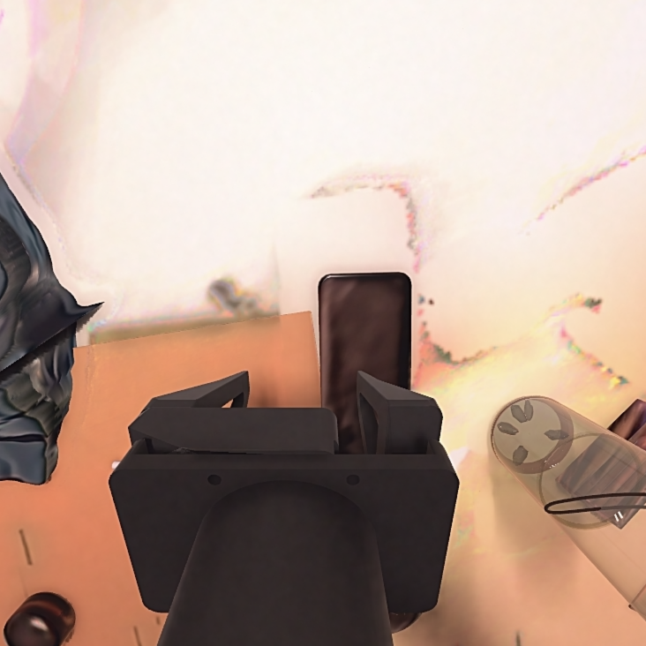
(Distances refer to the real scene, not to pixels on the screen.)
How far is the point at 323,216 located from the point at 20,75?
26.4 cm

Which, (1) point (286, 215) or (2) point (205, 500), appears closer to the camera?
(2) point (205, 500)

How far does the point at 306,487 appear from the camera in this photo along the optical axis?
0.100 metres

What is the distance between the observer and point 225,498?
0.335 feet

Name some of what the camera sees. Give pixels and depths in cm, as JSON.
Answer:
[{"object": "clear bottle", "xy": [597, 498], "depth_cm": 19.0}, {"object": "dark round bottle cap", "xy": [50, 610], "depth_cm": 32.5}]

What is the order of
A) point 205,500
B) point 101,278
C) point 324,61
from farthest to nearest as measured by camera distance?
point 101,278 → point 324,61 → point 205,500

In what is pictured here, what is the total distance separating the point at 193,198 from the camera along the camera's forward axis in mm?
285

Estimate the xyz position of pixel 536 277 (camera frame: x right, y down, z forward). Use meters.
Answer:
(0.181, -0.039, 0.296)

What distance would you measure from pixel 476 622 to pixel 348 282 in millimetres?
359

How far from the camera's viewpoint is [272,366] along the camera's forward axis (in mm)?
305

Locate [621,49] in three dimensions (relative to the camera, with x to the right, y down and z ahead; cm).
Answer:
(23.3, -21.4, 26.9)

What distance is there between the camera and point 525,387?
31.1cm

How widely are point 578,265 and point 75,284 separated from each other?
1.408ft

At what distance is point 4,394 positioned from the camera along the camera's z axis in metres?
0.277

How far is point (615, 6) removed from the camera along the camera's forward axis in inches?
10.40

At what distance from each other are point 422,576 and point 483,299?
0.234m

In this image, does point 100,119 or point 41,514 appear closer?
point 100,119

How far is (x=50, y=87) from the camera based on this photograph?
0.892 ft
